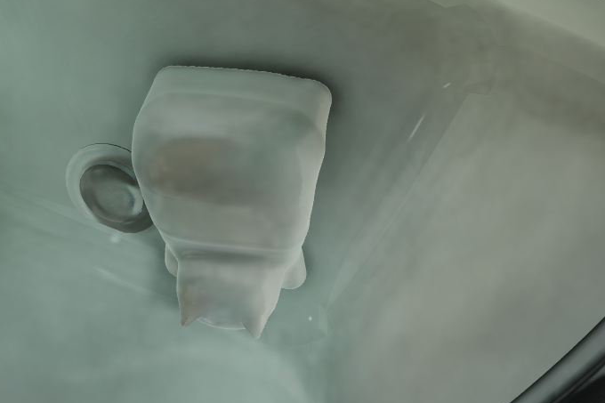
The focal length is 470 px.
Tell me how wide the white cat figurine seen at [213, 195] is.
7.7 centimetres
